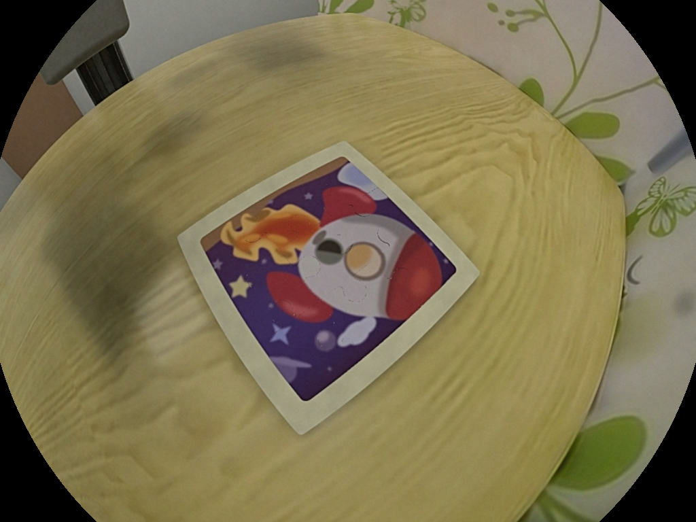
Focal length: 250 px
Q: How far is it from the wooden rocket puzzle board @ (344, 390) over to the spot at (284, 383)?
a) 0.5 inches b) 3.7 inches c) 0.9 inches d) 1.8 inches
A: c
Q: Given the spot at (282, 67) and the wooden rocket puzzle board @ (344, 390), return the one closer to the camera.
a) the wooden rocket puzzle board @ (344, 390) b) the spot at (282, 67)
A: a
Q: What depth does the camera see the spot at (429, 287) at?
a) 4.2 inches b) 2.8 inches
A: a
